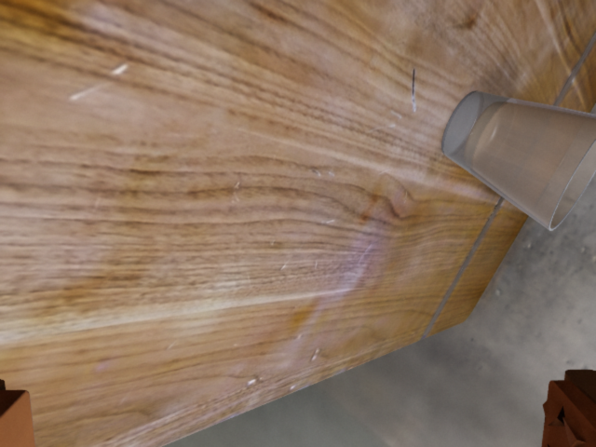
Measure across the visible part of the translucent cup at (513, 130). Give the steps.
Real size ≈ 12.7 cm
Edge pixels: (464, 96), (588, 183)
Apparent size = √((588 − 464)² + (183 − 96)²) = 151 px
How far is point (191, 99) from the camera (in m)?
0.22
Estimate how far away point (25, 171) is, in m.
0.18
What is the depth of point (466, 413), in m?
0.91
